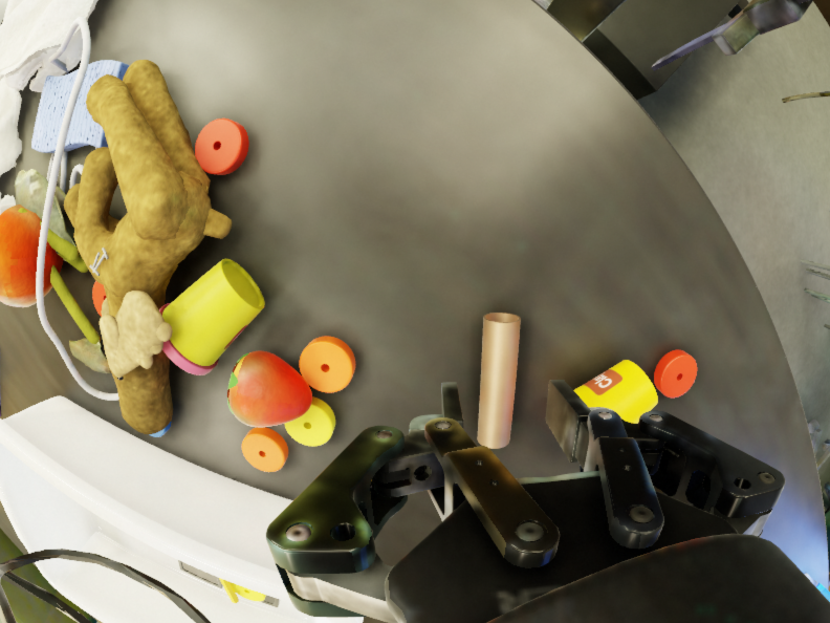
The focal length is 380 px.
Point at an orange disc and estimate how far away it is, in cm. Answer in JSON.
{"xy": [323, 360], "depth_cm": 21.8}
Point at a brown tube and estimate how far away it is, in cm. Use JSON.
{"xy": [496, 419], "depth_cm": 22.1}
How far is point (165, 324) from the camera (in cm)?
16.1
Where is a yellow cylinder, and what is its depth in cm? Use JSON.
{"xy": [220, 309], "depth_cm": 18.0}
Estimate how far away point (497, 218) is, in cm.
20.8
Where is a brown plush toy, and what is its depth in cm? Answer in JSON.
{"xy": [125, 256], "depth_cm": 15.5}
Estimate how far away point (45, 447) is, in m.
0.168
